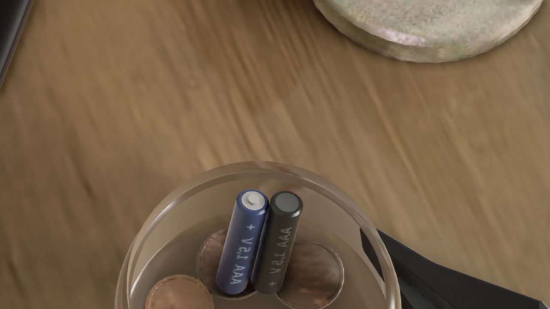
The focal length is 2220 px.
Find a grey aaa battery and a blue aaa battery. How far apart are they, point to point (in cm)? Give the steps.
Grey aaa battery: at (273, 256), depth ≈ 68.7 cm
Blue aaa battery: at (238, 272), depth ≈ 69.5 cm
Difference in the image plane ≈ 1.2 cm
Depth difference = 69.5 − 68.7 = 0.8 cm
Total distance = √(difference in the image plane² + depth difference²) = √(1.2² + 0.8²) = 1.4 cm
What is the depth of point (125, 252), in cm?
71.9
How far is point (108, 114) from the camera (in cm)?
73.7
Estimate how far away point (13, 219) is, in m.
0.72
